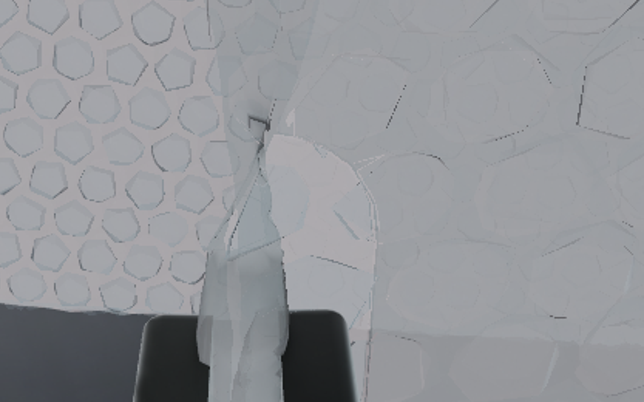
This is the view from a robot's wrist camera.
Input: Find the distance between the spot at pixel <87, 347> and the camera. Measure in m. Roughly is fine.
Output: 0.28
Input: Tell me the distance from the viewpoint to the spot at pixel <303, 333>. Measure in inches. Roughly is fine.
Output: 4
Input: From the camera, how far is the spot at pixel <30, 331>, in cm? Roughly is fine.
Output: 28
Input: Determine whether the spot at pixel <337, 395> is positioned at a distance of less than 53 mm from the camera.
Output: nope
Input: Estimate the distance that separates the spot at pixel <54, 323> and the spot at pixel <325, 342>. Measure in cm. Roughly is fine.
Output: 19
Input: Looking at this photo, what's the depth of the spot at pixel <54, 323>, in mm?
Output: 276
